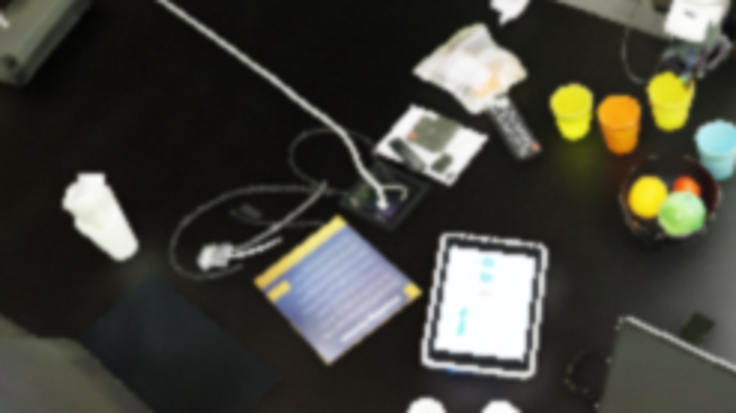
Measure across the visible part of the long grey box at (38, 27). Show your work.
Actual span: about 14.4 cm
Endpoints: (9, 3), (56, 42)
Apparent span = sqrt((56 - 9)^2 + (42 - 3)^2) = 61 px
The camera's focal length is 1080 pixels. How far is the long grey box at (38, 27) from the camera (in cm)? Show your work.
Depth = focal length * actual span / apparent span = 1080 * 14.4 / 61 = 255.0 cm
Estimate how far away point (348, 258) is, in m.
2.04
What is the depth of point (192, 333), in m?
2.01
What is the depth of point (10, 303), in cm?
213.4
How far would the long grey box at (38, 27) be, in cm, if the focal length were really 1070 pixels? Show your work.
Depth = focal length * actual span / apparent span = 1070 * 14.4 / 61 = 252.6 cm
